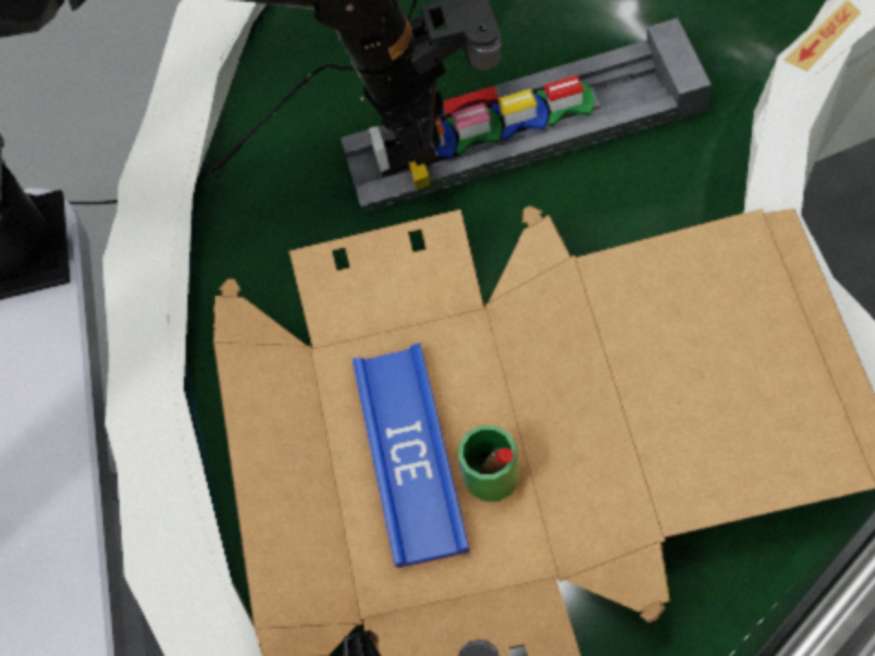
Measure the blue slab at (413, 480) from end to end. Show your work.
Physical size ≈ 18.9 cm
Endpoints: (385, 355), (432, 560)
Size in the image = √((432 - 385)² + (560 - 355)²) = 210 px
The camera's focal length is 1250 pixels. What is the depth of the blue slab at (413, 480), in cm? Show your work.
Distance = focal length × physical size / size in the image = 1250 × 18.9 / 210 = 112.5 cm
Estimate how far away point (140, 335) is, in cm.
113.9
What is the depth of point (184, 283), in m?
1.159
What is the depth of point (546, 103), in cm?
119.8
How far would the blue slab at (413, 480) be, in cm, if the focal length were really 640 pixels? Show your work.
Distance = focal length × physical size / size in the image = 640 × 18.9 / 210 = 57.6 cm
